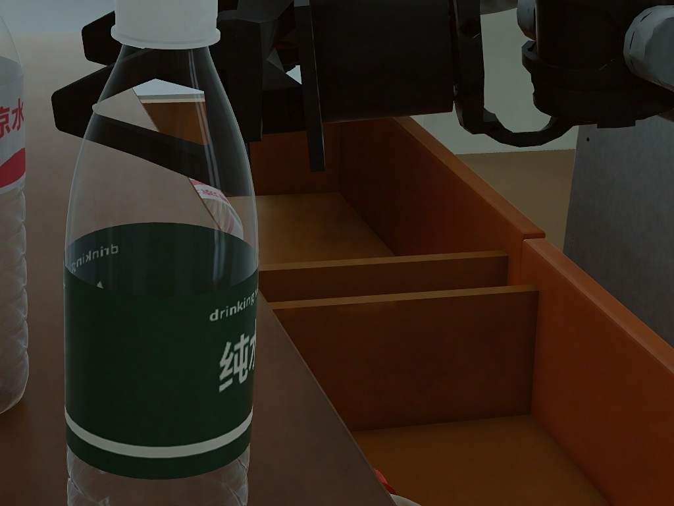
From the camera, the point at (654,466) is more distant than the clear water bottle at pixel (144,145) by 37.7 cm.
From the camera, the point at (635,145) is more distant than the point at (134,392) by 54.4 cm.
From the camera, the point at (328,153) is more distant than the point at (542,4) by 74.8 cm.
